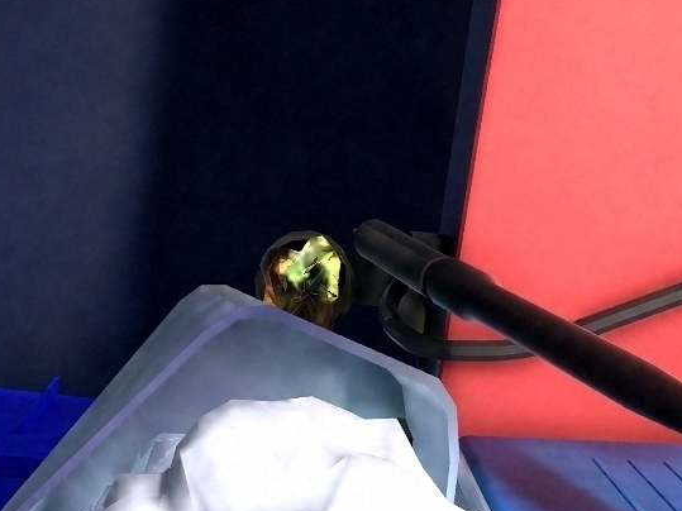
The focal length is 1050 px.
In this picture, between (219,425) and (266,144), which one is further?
(266,144)

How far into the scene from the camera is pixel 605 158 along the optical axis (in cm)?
28.5

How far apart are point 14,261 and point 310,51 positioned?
35.5 cm

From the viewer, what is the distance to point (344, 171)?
1022mm

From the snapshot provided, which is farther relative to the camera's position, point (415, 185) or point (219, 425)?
point (415, 185)

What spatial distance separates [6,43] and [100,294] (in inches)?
10.17

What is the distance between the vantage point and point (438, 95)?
1.016 m

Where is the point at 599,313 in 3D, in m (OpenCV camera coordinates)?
(0.069, 0.015, 0.287)

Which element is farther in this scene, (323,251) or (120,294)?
(120,294)

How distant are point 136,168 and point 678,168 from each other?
782 mm

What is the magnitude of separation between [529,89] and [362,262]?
12.8 centimetres

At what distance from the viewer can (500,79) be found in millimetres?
281

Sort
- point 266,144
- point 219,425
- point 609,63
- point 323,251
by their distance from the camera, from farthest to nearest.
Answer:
point 266,144 → point 323,251 → point 609,63 → point 219,425

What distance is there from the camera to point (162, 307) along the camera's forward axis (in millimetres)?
1033

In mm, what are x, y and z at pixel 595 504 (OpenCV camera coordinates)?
(57, 56, 241)

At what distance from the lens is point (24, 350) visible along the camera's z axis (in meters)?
1.032

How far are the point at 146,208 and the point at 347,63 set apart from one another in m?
0.240

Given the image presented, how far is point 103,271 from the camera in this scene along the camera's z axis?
40.33 inches

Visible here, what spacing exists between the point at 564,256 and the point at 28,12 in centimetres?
81.8

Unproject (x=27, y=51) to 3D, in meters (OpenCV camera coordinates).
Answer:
(-0.301, -0.196, 0.990)

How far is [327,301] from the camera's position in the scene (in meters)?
0.361

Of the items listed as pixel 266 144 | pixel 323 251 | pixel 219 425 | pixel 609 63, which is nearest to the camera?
pixel 219 425

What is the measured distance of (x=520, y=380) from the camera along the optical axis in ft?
0.960
